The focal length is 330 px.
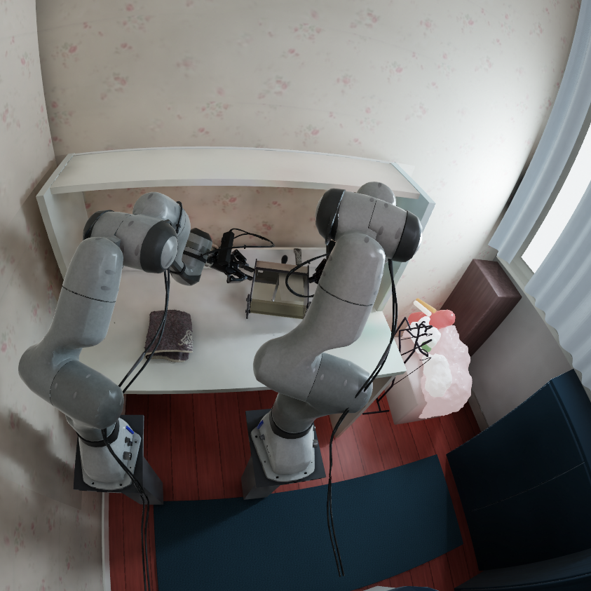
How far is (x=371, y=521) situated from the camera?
4.564 ft

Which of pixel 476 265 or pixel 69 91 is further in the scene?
pixel 476 265

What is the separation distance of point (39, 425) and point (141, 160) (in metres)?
0.87

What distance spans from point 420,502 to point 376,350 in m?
1.05

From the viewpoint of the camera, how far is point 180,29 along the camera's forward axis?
0.68 meters

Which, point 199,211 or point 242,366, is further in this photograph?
point 199,211

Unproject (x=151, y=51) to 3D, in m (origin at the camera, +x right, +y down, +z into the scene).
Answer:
(-0.389, -0.721, 0.704)

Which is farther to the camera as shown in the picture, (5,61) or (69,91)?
(69,91)

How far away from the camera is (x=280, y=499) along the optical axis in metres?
1.40

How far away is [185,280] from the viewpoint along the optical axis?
0.95m

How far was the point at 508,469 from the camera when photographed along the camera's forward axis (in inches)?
48.96

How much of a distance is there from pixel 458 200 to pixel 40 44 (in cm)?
179.1

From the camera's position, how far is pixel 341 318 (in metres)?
0.56

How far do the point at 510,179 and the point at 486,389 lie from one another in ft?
4.26

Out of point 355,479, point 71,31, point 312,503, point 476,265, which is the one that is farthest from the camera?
point 476,265

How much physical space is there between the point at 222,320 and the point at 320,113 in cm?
80.8

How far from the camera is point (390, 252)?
1.976 ft

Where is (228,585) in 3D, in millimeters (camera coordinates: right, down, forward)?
(-231, 1303, 1047)

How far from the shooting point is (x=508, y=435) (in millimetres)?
1290

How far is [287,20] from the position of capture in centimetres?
74.0

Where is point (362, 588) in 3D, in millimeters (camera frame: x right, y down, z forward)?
(405, 1412, 1137)

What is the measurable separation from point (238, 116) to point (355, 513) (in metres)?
1.82

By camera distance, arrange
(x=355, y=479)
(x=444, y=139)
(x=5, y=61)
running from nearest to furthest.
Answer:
(x=5, y=61) → (x=444, y=139) → (x=355, y=479)
